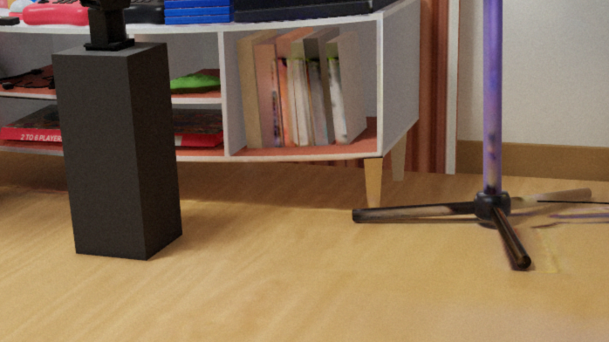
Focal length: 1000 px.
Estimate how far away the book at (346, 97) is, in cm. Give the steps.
Actual span: about 20.2 cm
Edge pixels: (341, 34), (351, 141)
Span in pixels = sqrt((351 - 341)^2 + (141 - 34)^2) = 107 px
Depth = focal length * actual span / span in pixels = 1000 * 20.2 / 107 = 188.8 cm
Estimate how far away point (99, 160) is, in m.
1.673
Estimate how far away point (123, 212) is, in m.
1.694
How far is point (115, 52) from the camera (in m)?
1.623
